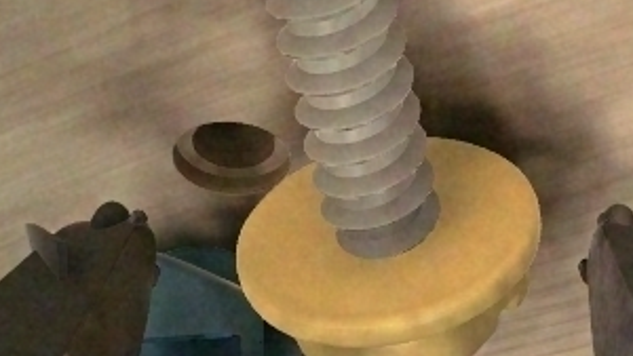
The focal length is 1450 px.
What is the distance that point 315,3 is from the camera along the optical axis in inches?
5.33

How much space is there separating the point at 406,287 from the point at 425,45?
28 millimetres

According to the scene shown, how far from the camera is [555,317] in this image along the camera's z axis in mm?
201

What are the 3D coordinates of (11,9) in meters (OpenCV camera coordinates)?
(-0.032, -0.018, 0.155)

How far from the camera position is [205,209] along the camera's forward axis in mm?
183

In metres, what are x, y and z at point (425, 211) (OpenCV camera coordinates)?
(0.012, 0.004, 0.153)

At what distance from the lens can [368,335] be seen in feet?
0.47

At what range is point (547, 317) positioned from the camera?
0.659 feet

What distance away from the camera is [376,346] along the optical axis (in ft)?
0.48

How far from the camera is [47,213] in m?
0.18

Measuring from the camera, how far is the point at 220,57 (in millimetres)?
160

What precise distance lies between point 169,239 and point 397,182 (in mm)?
51
